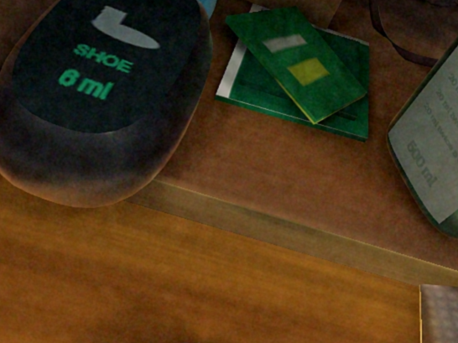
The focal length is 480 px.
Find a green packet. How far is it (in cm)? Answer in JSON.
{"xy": [305, 93], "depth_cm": 24.8}
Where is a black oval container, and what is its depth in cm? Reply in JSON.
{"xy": [74, 147], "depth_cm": 16.4}
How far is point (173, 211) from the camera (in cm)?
22.2
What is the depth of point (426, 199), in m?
0.23
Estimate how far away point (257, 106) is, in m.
0.24
